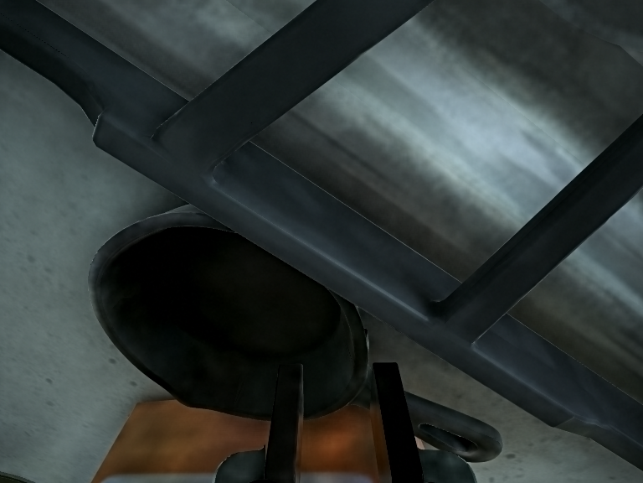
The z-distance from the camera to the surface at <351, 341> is fourteen centimetres.
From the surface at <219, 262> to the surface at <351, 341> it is five centimetres.
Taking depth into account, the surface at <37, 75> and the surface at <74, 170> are three centimetres apart.
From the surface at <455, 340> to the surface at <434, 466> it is three centimetres.
